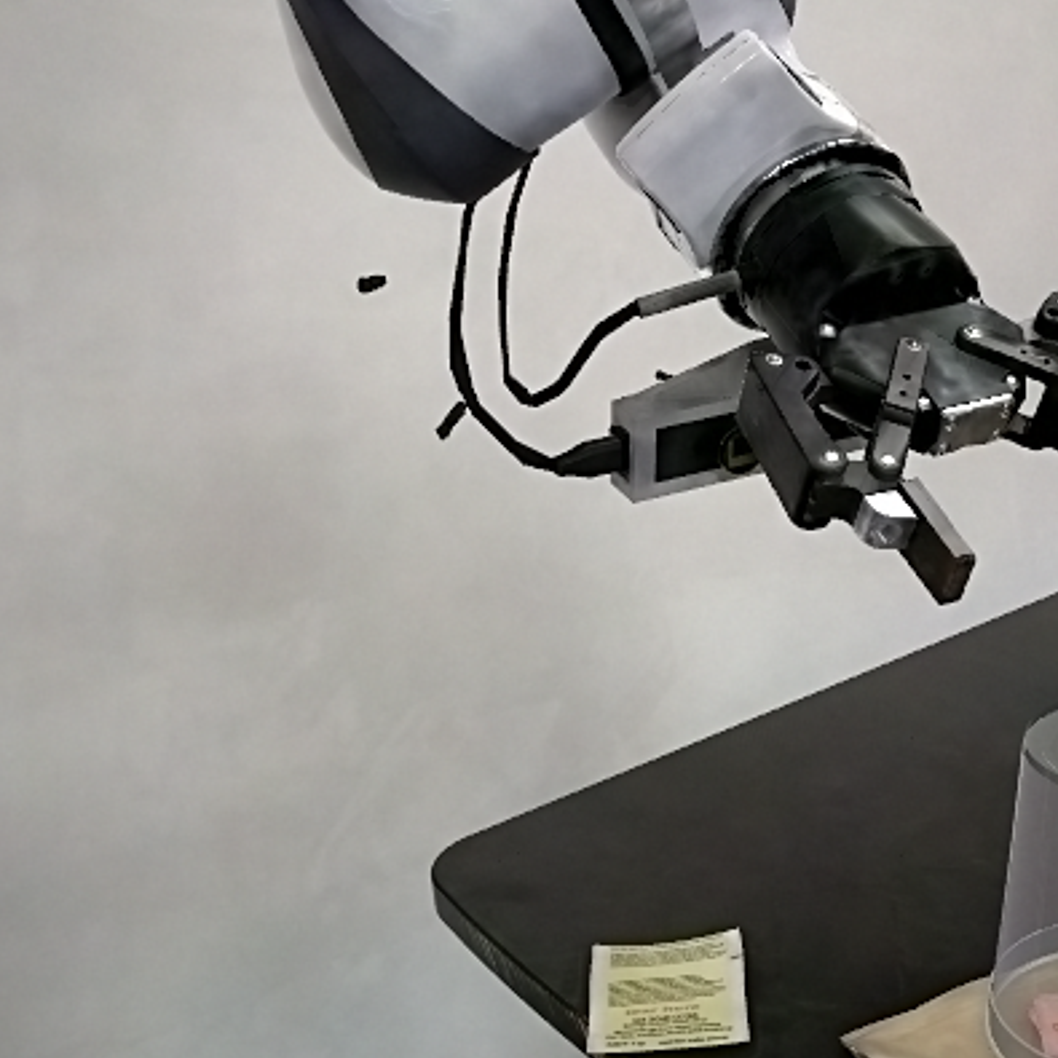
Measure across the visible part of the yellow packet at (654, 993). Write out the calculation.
True size ≈ 5.6 cm
Endpoints: (589, 999), (744, 986)
Size in the image = sqrt((744 - 589)^2 + (999 - 986)^2) = 156 px
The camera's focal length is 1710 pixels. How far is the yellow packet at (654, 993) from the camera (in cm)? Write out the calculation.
Depth = focal length * true size / size in the image = 1710 * 5.6 / 156 = 61.4 cm
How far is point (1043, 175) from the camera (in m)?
2.067
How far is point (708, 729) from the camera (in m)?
1.842
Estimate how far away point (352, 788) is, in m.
1.495
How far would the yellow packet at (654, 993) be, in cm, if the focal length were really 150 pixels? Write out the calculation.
Depth = focal length * true size / size in the image = 150 * 5.6 / 156 = 5.4 cm
